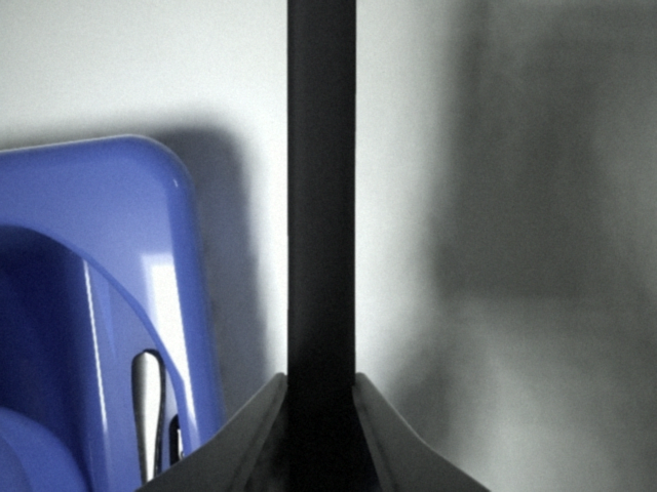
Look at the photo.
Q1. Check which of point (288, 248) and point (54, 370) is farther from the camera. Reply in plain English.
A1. Point (54, 370) sits farther back.

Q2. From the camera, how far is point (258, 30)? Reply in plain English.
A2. I'd estimate 19.9 cm.

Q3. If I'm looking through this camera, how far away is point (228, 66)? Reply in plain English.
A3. 20.0 cm from the camera.

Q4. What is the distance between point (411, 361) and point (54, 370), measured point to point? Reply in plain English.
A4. My estimate is 12.3 cm.

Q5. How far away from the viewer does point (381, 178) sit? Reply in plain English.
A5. Maybe 20.0 cm.

